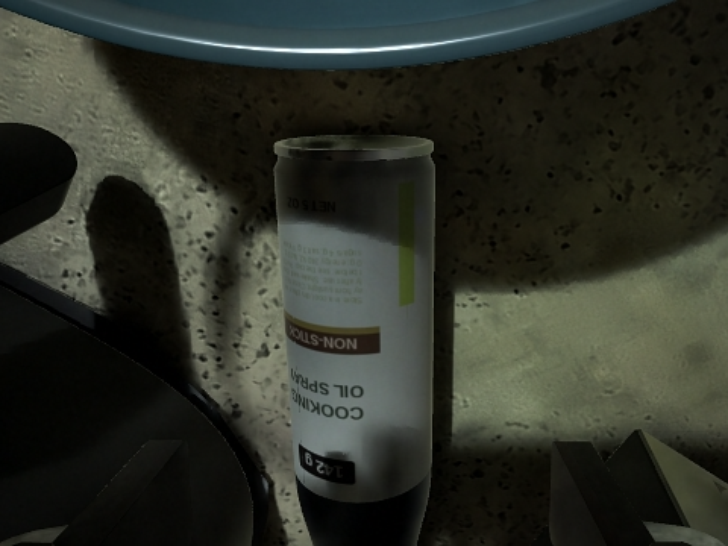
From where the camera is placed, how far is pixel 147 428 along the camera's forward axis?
227mm

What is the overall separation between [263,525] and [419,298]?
0.484ft

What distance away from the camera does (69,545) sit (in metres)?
0.09

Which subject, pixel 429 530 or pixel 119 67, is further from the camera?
pixel 429 530

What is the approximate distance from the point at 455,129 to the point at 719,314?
0.404ft

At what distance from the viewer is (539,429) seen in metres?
0.25

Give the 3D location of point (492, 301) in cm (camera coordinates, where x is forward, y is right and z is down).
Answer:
(23.7, 5.0, 1.1)

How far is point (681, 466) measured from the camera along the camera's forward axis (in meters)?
0.20

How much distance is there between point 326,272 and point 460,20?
4.12 inches

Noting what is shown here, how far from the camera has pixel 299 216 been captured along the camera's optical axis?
18.7cm

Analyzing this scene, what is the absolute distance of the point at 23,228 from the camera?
19.0cm

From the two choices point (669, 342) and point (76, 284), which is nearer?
point (669, 342)

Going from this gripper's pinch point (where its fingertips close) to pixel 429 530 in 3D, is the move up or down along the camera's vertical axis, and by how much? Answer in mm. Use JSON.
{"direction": "down", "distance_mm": 73}

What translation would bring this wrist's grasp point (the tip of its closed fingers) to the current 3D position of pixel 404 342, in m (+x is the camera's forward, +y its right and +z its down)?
(0.065, 0.011, -0.020)

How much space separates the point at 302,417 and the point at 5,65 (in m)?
0.17

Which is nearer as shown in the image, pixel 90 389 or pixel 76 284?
pixel 90 389

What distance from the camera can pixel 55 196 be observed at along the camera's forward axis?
0.20 metres

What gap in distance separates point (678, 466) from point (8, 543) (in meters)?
0.19

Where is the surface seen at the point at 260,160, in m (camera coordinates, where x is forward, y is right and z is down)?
(0.235, -0.039, -0.043)

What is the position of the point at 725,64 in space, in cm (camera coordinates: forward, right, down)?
(19.9, 12.3, -7.1)

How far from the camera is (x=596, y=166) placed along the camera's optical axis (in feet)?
0.71

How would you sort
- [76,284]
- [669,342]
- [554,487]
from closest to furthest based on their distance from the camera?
[554,487] < [669,342] < [76,284]

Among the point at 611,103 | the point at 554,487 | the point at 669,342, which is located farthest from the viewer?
the point at 669,342

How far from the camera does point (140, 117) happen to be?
0.24m

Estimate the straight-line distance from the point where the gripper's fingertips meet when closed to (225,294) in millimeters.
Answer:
139

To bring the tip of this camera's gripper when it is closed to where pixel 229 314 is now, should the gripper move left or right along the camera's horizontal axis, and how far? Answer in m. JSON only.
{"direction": "left", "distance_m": 0.057}

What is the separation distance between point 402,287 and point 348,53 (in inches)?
4.10
